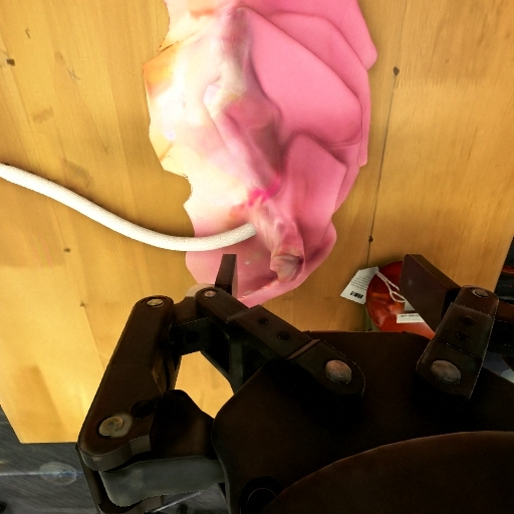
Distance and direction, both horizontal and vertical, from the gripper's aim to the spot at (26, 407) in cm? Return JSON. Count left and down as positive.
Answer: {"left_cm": 33.2, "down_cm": 27.0}
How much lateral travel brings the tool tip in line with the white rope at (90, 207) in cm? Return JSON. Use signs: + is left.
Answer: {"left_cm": 18.2}
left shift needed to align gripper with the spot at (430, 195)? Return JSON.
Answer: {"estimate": false}
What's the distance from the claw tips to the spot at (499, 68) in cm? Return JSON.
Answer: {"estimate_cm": 23.4}
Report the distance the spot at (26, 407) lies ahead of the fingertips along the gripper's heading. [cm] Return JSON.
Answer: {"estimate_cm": 12.3}
